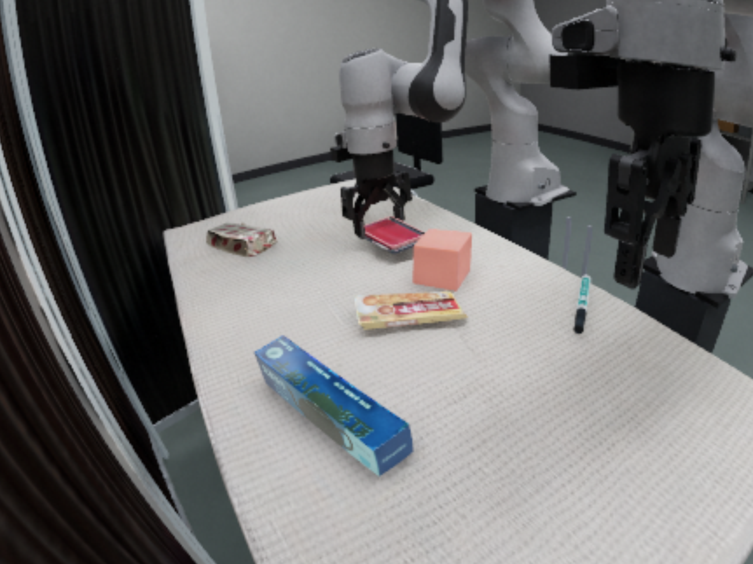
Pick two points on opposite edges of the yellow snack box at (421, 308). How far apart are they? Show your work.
Actual size ≈ 14.6 cm
Edge pixels: (356, 312), (461, 307)
Size in pixels = √((461 − 356)² + (312 − 307)²) = 105 px
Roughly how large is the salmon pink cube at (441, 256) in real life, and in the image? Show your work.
Actual size ≈ 9.3 cm
Edge pixels: (439, 288), (444, 230)
Size in pixels = √((444 − 439)² + (288 − 230)²) = 58 px
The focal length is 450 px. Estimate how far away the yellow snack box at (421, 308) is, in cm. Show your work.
Depth = focal length × actual size ÷ size in pixels = 450 × 14.6 ÷ 105 = 62.6 cm
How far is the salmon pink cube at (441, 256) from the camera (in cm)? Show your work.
Depth = focal length × actual size ÷ size in pixels = 450 × 9.3 ÷ 58 = 72.2 cm
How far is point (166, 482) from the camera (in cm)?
103.2
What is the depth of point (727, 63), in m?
0.435
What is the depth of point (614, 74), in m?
0.295
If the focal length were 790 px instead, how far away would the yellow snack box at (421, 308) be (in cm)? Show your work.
Depth = focal length × actual size ÷ size in pixels = 790 × 14.6 ÷ 105 = 109.8 cm
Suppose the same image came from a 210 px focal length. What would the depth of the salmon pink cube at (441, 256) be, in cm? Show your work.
Depth = focal length × actual size ÷ size in pixels = 210 × 9.3 ÷ 58 = 33.7 cm
